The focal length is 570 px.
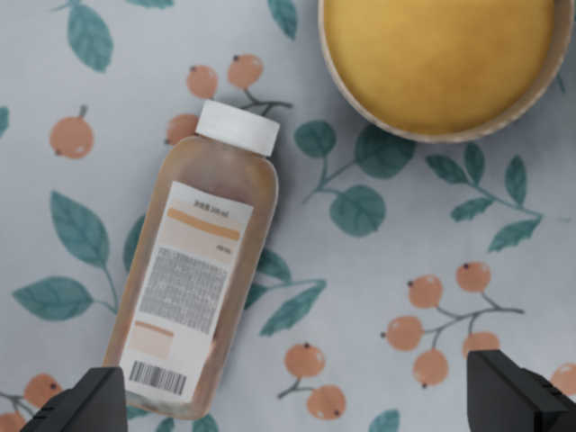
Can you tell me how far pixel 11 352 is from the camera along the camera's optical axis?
331 millimetres

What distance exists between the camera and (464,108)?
27.6 cm

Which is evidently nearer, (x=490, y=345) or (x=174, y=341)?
(x=174, y=341)

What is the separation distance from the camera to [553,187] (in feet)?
1.064

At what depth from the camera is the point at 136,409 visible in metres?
0.336

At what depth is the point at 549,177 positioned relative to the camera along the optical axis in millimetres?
324

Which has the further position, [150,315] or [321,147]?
[321,147]

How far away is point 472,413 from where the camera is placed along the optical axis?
139 mm

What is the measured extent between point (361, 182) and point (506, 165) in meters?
0.083

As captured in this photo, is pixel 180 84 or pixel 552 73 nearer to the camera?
pixel 552 73

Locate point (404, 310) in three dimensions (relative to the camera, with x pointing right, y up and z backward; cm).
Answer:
(6.8, -5.5, -33.1)

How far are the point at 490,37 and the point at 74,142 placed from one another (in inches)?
8.91

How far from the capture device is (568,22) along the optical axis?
260mm

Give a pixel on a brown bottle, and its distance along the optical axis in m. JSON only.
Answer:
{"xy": [200, 228], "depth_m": 0.284}

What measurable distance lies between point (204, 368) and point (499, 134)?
20.7cm

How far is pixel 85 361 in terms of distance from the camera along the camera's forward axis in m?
0.332

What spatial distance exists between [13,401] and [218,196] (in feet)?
0.599

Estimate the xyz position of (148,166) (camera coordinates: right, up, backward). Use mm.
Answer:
(-79, 28, -320)
